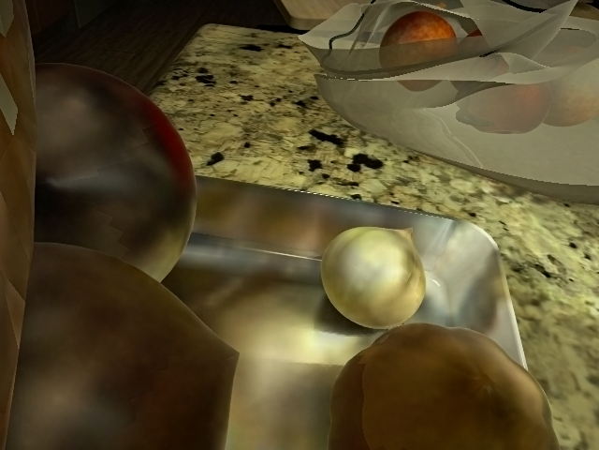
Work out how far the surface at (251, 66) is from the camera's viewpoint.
47 centimetres
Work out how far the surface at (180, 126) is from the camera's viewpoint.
37 centimetres
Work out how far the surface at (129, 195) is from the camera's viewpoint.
17 centimetres
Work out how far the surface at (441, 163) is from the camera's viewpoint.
36 centimetres
